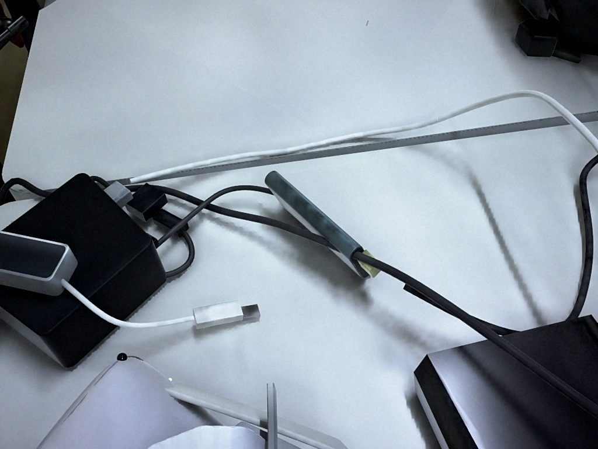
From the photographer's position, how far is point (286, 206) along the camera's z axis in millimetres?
525

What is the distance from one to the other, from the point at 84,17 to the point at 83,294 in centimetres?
45.2

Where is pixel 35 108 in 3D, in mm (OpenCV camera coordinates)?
(-277, -122, 661)

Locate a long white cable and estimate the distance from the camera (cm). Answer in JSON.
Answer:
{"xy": [254, 153], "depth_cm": 58.0}

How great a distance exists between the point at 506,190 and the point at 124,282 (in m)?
0.329

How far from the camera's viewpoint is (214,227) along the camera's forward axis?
0.543m

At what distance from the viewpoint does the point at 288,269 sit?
0.510 meters

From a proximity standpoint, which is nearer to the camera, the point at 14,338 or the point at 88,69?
the point at 14,338

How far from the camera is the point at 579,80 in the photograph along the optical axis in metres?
0.630

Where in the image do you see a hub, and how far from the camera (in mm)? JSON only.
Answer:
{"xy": [27, 261], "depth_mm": 439}

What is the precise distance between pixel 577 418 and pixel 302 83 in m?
0.415

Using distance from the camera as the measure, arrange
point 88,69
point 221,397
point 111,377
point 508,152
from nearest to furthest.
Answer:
point 111,377, point 221,397, point 508,152, point 88,69

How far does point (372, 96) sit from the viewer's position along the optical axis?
2.088 feet

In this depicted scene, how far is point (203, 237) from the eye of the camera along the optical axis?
0.537 metres

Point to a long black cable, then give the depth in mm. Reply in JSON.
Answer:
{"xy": [317, 240], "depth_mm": 476}

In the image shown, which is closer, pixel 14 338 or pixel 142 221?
pixel 14 338

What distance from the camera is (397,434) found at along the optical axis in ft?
1.380

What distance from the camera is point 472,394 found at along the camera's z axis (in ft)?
1.308

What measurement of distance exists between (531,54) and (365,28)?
0.181 m

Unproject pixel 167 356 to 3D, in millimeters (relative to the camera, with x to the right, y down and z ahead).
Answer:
(-98, 98, 469)
